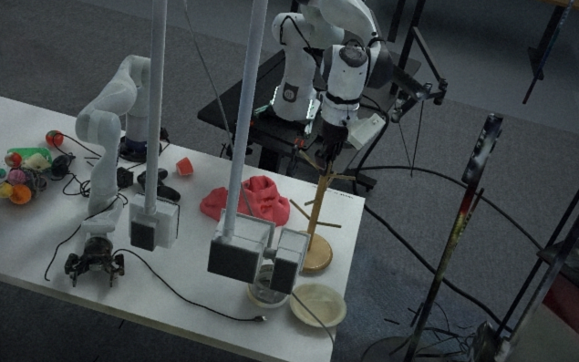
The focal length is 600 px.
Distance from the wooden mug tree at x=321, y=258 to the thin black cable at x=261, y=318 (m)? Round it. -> Just about 0.3 meters.
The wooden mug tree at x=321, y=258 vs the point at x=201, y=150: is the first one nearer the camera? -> Yes
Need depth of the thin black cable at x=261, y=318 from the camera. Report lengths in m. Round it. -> 1.6 meters.
